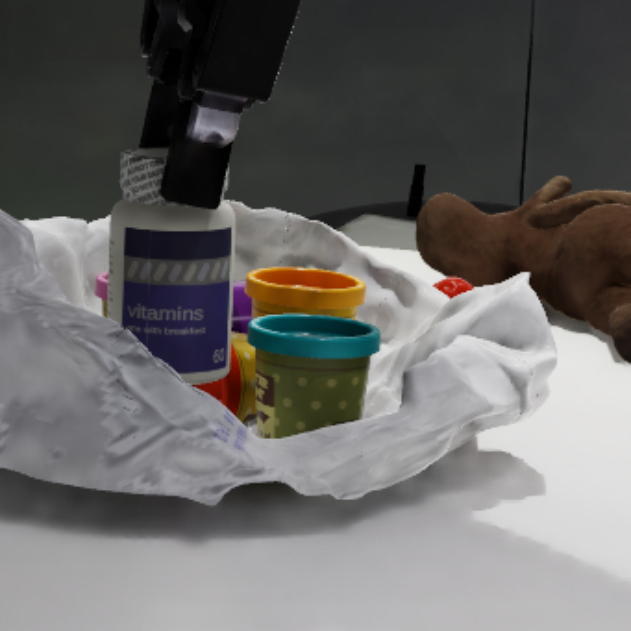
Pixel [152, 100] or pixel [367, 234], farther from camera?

Pixel [367, 234] is the more distant one.

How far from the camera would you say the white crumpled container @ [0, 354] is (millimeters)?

Somewhere near 948 mm.

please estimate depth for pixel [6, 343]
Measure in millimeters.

About 948 mm from the camera.

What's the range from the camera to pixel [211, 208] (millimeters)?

974 mm, roughly.

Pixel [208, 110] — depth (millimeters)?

Looks like 953 mm.

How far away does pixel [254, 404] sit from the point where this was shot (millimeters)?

It's about 1049 mm away.

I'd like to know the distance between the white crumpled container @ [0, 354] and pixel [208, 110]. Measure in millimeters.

It comes to 114 mm.

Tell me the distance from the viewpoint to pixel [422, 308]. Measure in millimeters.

That's 1167 mm.

